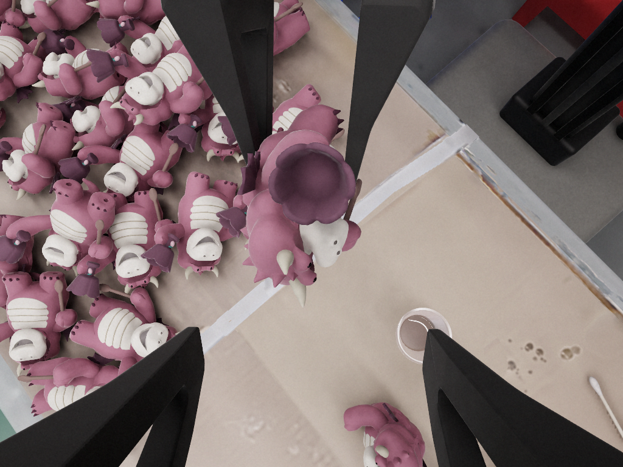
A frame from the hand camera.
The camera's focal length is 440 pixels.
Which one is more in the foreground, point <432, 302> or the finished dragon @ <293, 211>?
The finished dragon @ <293, 211>, it seems.
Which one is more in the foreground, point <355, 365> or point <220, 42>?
Point <220, 42>, it seems.
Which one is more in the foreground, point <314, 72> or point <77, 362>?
Point <77, 362>, it seems.
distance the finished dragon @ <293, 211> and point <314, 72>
I get 0.287 m.
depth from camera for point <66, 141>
The depth is 0.342 m.
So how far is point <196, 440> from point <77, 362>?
approx 0.107 m
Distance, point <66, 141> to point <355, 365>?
That's roughly 0.284 m.
